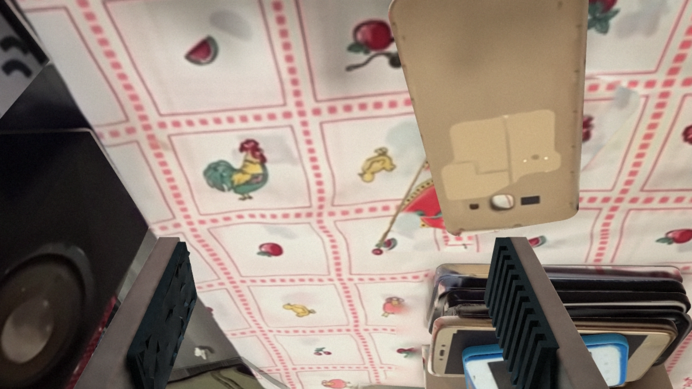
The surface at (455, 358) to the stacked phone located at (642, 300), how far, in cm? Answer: 12.5 cm
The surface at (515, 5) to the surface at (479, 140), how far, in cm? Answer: 7.3 cm
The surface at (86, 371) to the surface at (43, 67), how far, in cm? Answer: 18.9 cm
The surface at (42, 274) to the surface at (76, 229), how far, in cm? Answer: 3.1 cm
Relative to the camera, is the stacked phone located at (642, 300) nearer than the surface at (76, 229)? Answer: no
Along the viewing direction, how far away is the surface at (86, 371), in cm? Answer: 10.6 cm
